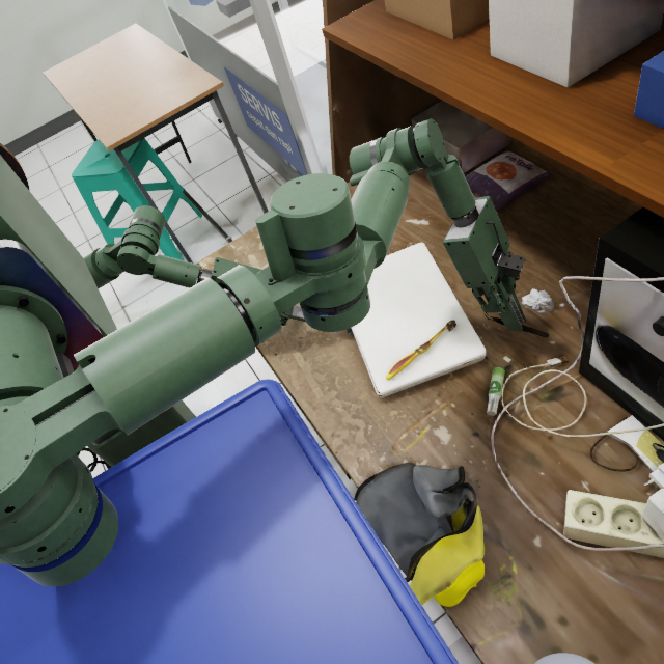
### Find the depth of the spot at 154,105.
about 1.96 m

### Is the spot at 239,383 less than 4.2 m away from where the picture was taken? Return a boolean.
true

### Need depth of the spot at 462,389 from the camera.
about 0.97 m

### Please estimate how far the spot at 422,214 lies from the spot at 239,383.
about 1.07 m

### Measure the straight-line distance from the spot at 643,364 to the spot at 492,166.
about 0.63 m

